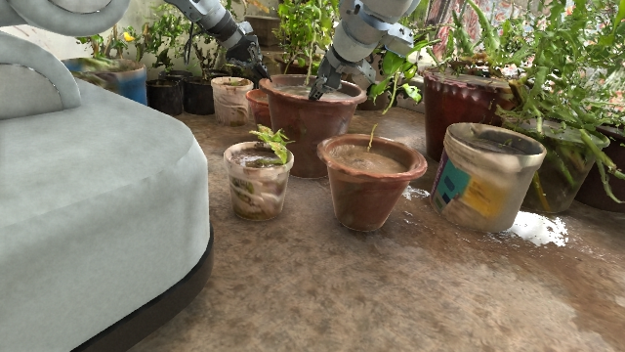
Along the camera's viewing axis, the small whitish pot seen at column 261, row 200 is 69.2cm out.
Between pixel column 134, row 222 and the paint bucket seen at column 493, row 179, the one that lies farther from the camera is the paint bucket seen at column 493, row 179.
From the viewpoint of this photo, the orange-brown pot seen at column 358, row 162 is 73.1cm away.
